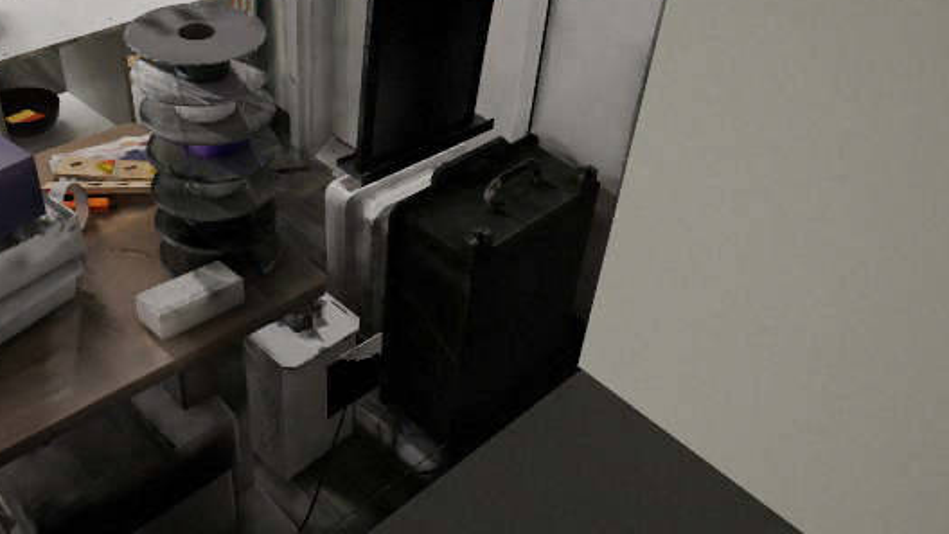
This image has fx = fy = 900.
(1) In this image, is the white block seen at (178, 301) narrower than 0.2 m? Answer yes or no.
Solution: Yes
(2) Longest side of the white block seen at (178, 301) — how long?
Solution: 0.16 m end to end.
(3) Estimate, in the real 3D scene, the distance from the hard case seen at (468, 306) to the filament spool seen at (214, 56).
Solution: 0.85 m or so.
